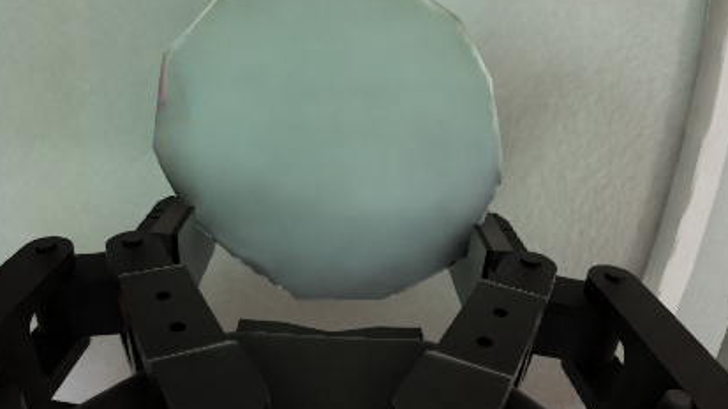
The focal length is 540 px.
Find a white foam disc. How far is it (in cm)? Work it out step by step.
Pixel: (316, 191)
Opposite edges: (185, 205), (481, 57)
Size in pixels = √((481 - 185)² + (205 - 57)²) = 331 px
Physical size ≈ 7.9 cm
Distance = focal length × physical size / size in pixels = 540 × 7.9 / 331 = 12.9 cm
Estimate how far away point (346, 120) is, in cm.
12.3
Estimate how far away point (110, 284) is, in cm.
10.1
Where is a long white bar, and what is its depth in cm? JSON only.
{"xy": [702, 140], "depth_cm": 23.8}
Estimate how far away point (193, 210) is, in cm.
12.6
